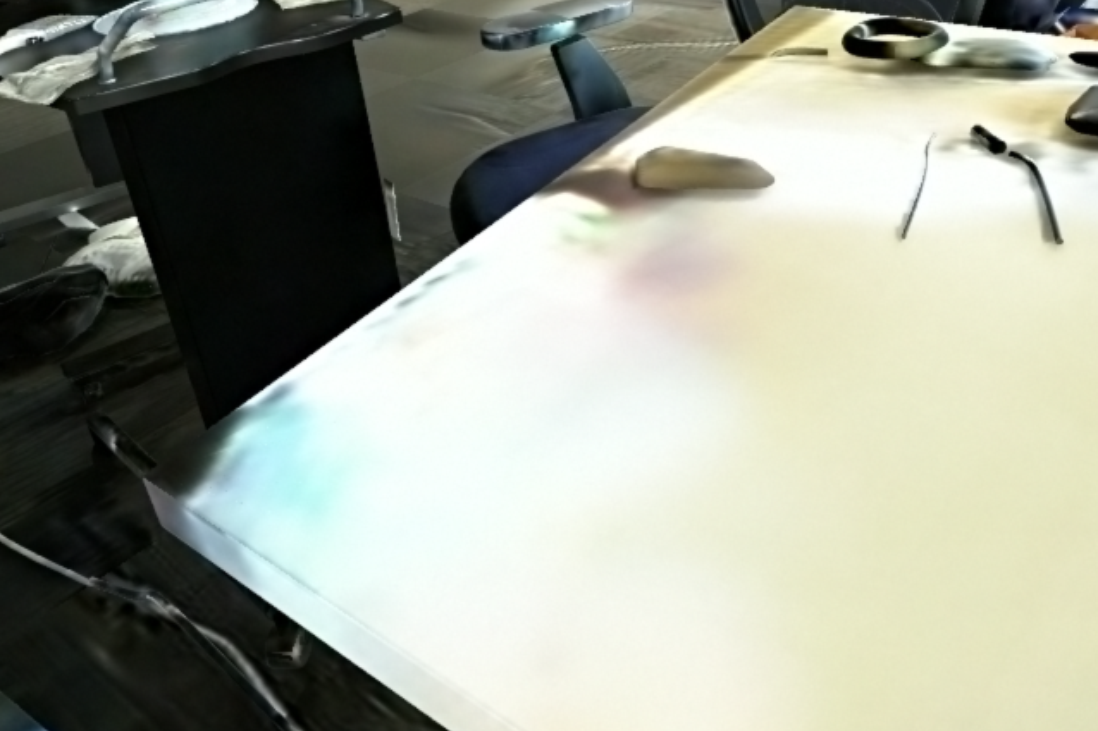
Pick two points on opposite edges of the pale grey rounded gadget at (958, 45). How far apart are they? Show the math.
Real size ≈ 15.6 cm
Edge pixels: (845, 33), (1058, 57)
Size in the image = √((1058 - 845)² + (57 - 33)²) = 214 px
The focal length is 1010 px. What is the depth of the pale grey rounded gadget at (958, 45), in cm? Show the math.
Depth = focal length × real size / size in the image = 1010 × 15.6 / 214 = 73.6 cm
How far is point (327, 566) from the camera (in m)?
0.356
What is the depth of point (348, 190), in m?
1.252
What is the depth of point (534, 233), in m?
0.572
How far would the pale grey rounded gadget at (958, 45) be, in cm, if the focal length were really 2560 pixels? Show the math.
Depth = focal length × real size / size in the image = 2560 × 15.6 / 214 = 186.6 cm
